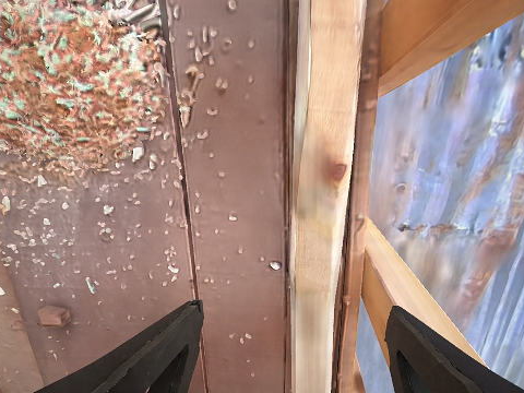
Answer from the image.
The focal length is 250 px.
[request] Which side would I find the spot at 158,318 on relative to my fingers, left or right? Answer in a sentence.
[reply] Pretty sure it's left.
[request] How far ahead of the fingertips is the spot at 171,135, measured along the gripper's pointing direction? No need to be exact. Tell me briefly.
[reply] 0.15m from the fingertips.
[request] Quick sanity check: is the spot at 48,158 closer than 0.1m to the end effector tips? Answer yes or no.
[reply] no
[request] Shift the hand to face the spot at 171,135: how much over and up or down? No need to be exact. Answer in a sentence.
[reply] That's 0.11m to the left and 0.05m up.
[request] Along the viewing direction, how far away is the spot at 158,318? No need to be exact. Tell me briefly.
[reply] 0.26m.
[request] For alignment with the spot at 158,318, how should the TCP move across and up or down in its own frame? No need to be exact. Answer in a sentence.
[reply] The gripper should go 0.14m to the left and 0.14m down.
